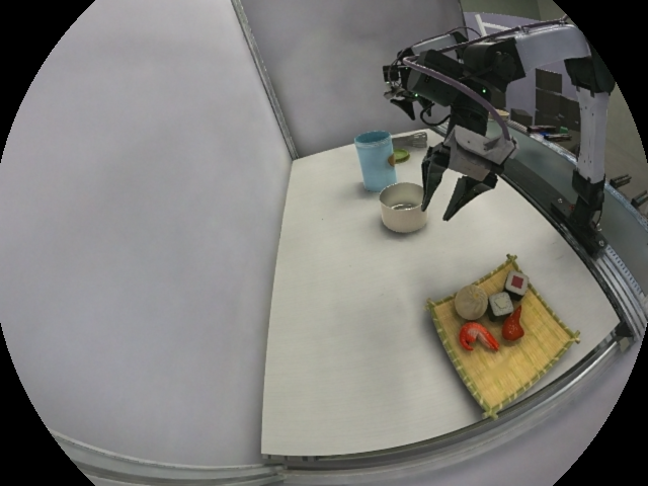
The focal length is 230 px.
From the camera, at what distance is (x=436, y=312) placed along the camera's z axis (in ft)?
1.064

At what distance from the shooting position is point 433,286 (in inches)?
15.18

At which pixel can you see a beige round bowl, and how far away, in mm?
(397, 200), 568 mm

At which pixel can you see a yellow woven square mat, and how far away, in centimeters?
[480,377], 23.4 centimeters

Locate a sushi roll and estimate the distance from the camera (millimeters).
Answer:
[513, 280], 292 millimeters

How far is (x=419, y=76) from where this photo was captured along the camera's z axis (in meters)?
0.211

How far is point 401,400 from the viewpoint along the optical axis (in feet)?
0.862

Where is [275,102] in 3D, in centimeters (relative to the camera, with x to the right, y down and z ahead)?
(-22.7, -66.1, 92.9)

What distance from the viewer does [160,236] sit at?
23.5cm

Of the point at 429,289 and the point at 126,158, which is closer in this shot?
the point at 126,158

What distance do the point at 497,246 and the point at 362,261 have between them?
30.2 centimetres

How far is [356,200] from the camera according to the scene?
65.3cm

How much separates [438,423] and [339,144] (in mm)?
1168

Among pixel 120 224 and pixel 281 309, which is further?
pixel 281 309

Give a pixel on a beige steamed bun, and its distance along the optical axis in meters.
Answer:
(470, 300), 0.297 meters

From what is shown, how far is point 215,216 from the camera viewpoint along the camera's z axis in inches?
14.63

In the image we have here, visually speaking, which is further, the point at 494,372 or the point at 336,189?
the point at 336,189

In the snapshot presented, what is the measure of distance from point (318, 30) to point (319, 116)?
44.0 centimetres

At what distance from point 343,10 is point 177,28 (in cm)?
80.1

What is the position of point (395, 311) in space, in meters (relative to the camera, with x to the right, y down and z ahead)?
(0.124, 0.119, 0.375)

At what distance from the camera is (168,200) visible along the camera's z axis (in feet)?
0.851
